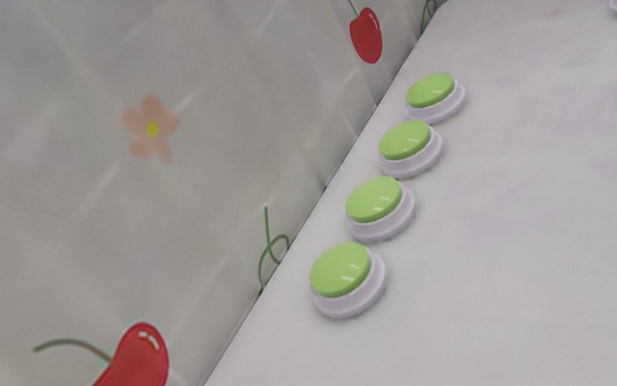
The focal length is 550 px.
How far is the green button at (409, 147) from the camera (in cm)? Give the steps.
Physical size ≈ 8.5 cm
Edge pixels: (380, 163), (438, 133)
Size in pixels = sqrt((438 - 380)^2 + (163 - 133)^2) = 65 px
Distance from the camera = focal length * physical size / size in pixels = 550 * 8.5 / 65 = 71.9 cm
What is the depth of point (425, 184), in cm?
67.7
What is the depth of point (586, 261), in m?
0.49
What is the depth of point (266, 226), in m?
0.69
